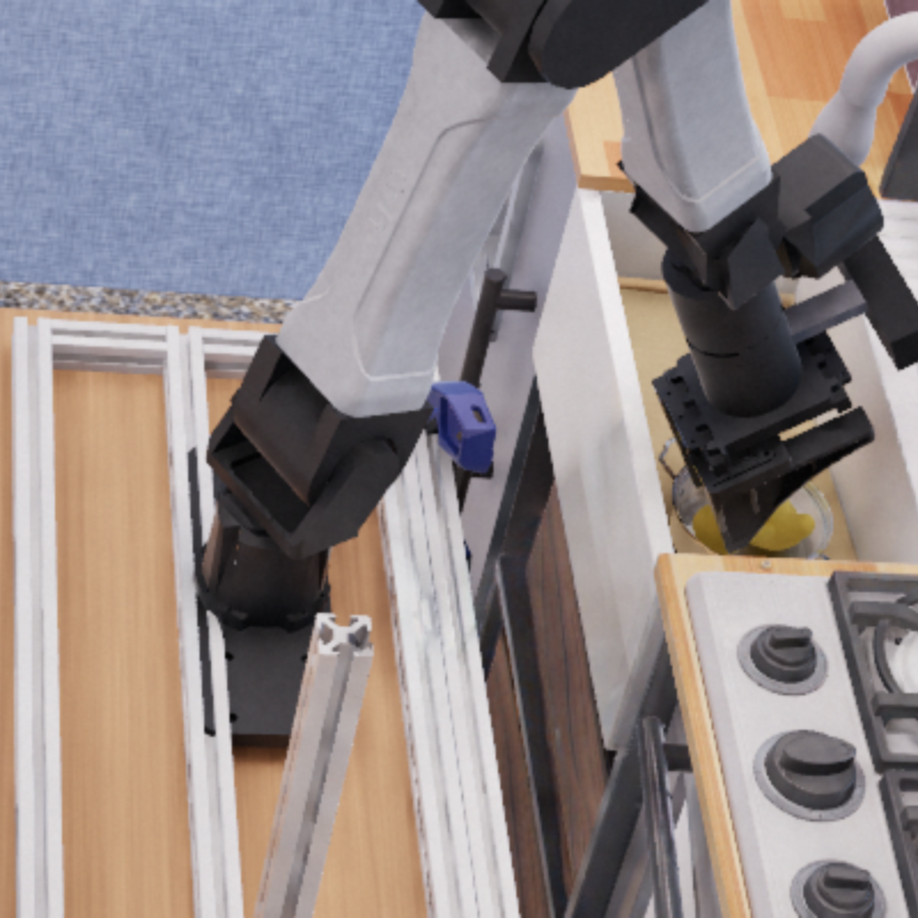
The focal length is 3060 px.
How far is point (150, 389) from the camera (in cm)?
167.7
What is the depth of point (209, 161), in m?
2.387
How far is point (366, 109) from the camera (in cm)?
237.3
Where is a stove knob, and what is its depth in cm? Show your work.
Location: (797, 765)
Endpoints: (764, 769), (856, 769)
Size in pixels = 856 - 764 = 92 px
Physical size ≈ 4.7 cm
Distance from the camera = focal length * physical size / size in pixels = 3060 * 4.7 / 92 = 156.3 cm
